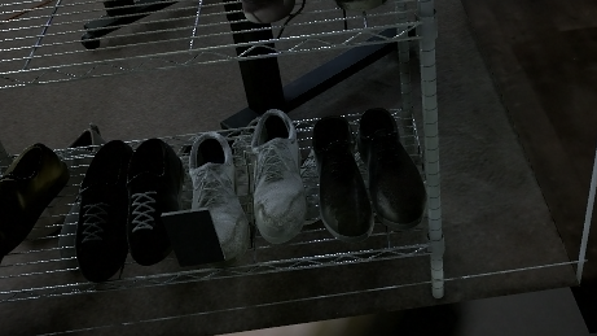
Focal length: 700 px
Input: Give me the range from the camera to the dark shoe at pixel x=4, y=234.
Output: 1.33 m.
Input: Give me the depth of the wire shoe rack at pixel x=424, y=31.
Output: 0.94 m.
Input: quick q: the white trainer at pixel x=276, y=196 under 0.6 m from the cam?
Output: No.
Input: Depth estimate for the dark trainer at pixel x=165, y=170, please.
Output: 1.34 m.
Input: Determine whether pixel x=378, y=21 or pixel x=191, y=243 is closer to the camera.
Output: Pixel x=191, y=243.
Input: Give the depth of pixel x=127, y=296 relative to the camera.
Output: 1.43 m.
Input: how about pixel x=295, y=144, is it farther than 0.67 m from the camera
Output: Yes.
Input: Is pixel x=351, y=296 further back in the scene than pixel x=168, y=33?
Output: No.
